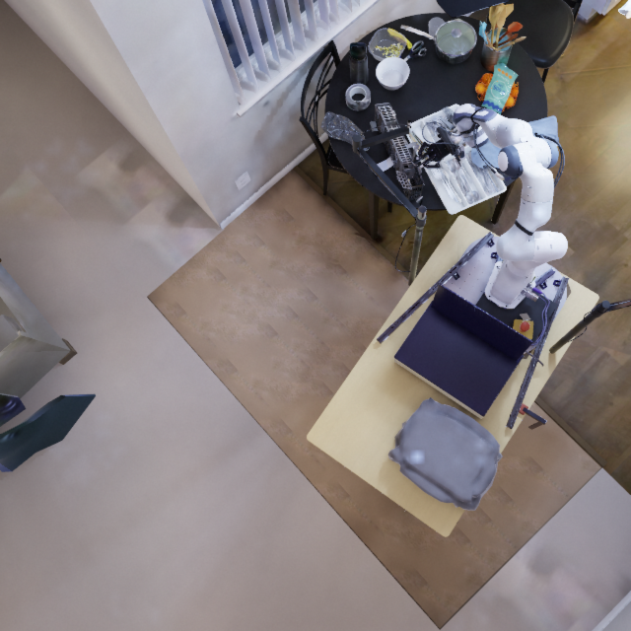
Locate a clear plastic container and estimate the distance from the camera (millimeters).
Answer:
(386, 38), 3501 millimeters

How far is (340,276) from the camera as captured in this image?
396.8 cm

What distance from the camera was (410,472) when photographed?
2.725 m

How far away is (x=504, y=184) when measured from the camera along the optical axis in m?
3.204

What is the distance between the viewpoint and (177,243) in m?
4.106

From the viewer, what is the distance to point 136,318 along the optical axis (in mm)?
4005

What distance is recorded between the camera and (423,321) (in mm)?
2836

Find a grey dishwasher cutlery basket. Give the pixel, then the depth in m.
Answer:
(402, 177), 3.213 m

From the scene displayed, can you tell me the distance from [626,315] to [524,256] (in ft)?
4.981

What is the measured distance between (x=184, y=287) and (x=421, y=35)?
1.857 m

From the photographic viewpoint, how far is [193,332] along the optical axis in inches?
155.80

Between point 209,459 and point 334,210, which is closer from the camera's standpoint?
point 209,459

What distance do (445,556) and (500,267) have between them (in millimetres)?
1558

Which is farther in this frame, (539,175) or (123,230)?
(123,230)

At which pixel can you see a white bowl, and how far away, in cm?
(386, 68), 343.5 cm

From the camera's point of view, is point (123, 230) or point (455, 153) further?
point (123, 230)

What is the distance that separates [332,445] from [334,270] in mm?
1362

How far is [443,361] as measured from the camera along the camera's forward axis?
9.158ft

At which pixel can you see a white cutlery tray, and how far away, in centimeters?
(476, 185), 324.7 centimeters

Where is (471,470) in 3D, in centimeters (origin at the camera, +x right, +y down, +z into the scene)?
(60.2, 59.8, 269.5)

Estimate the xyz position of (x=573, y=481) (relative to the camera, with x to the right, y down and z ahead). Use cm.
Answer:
(131.9, 85.0, 357.9)

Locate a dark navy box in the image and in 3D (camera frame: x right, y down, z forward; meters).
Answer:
[480, 348], at (0.658, 0.132, 2.788)
